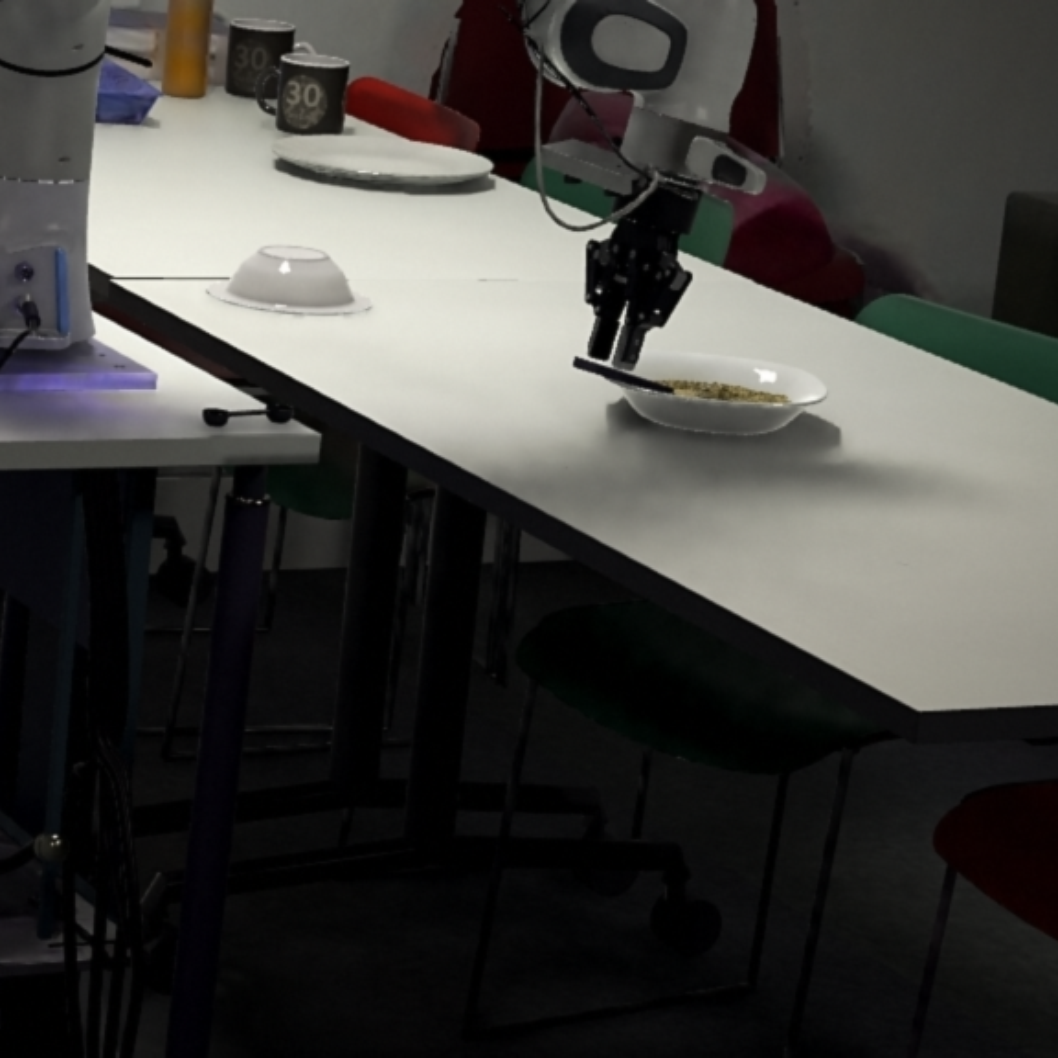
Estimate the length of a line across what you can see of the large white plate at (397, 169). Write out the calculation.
Real span ≈ 25.6 cm
Edge pixels: (271, 151), (489, 170)
Apparent span = √((489 − 271)² + (170 − 151)²) = 219 px
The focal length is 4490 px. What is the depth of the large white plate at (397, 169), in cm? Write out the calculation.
Distance = focal length × real span ÷ apparent span = 4490 × 25.6 ÷ 219 = 524.9 cm
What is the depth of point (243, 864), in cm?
464.9
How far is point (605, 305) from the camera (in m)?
4.021
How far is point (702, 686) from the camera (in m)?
4.344
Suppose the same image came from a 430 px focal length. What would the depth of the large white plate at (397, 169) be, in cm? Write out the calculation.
Distance = focal length × real span ÷ apparent span = 430 × 25.6 ÷ 219 = 50.3 cm
